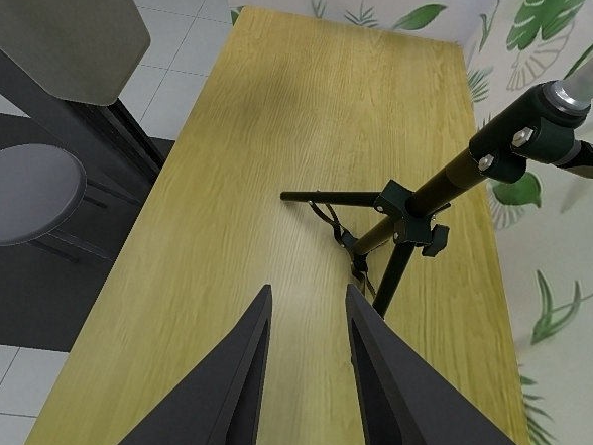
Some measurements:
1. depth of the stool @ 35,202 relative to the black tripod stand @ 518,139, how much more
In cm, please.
55 cm
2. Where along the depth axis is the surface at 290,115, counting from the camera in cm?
46 cm
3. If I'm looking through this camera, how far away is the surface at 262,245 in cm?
36 cm
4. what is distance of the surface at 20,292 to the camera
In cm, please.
99 cm
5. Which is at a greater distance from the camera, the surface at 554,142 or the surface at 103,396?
The surface at 103,396
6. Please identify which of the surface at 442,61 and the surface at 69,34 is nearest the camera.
The surface at 69,34
